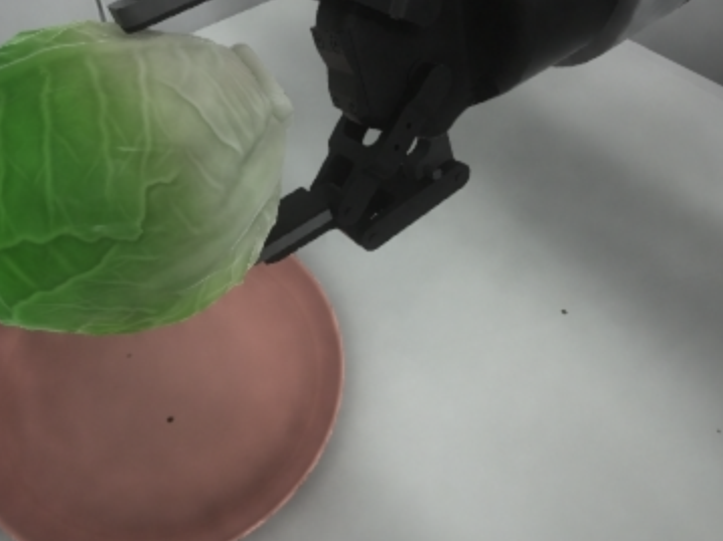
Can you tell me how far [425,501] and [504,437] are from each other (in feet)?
0.203

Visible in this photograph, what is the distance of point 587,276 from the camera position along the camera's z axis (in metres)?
0.386

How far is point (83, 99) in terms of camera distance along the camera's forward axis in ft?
0.353

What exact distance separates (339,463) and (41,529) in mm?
147

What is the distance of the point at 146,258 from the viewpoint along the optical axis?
0.400ft

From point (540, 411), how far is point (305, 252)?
7.12 inches

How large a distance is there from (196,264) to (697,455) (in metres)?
0.325

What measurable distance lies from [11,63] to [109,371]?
0.213m

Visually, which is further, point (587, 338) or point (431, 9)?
point (587, 338)

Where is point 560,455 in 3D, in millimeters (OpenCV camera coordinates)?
(112, 106, 308)

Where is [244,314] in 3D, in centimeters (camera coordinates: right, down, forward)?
(-7.6, 2.8, 31.9)

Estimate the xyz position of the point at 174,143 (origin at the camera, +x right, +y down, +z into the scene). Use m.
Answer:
(-0.045, -0.030, 0.116)

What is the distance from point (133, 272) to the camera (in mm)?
122

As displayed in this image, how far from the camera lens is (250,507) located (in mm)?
247

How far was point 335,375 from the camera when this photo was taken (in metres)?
0.284

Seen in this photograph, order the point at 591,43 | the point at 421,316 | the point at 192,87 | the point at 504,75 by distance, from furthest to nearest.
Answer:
the point at 421,316, the point at 591,43, the point at 504,75, the point at 192,87

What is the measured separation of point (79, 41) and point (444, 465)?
0.267m

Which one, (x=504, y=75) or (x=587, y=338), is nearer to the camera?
(x=504, y=75)

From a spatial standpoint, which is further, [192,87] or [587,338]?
[587,338]

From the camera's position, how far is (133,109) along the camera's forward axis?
111 mm

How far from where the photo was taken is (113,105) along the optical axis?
10.9 centimetres

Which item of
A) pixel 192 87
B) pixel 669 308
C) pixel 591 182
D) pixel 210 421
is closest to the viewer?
pixel 192 87

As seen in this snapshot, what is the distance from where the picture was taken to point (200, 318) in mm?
312
